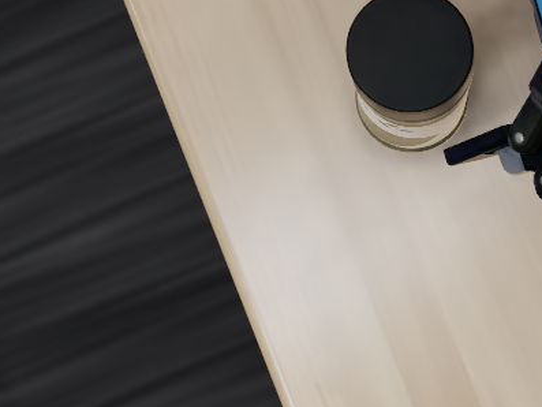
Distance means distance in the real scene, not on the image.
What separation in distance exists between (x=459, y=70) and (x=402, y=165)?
0.13 meters

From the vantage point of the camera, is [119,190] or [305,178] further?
[119,190]

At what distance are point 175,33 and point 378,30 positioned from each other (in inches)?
6.23

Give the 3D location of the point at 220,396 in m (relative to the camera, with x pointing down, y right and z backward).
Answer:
(0.172, -0.045, -1.922)

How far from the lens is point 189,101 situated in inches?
36.63

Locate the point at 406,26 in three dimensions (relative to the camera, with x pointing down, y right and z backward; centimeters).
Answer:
(-6.5, 5.0, -79.8)

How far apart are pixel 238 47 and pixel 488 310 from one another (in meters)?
0.16

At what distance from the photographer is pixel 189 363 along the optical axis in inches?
75.87

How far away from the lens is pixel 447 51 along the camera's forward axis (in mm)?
795

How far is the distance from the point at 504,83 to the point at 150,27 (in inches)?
6.09

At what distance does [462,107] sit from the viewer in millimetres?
864

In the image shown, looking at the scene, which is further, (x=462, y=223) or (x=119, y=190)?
(x=119, y=190)

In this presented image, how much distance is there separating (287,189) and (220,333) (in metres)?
1.01

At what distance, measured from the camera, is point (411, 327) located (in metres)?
0.91

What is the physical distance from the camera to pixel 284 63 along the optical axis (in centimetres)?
92.8

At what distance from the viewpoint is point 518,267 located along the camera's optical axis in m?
0.91

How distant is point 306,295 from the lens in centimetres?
91.7

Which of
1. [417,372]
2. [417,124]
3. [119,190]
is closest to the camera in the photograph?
[417,124]

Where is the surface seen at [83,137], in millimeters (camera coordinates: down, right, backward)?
(-60, -170, -1955)

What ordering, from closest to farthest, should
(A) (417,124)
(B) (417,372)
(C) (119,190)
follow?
(A) (417,124) → (B) (417,372) → (C) (119,190)

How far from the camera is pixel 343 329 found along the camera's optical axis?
0.91 m

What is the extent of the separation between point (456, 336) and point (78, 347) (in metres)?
1.06
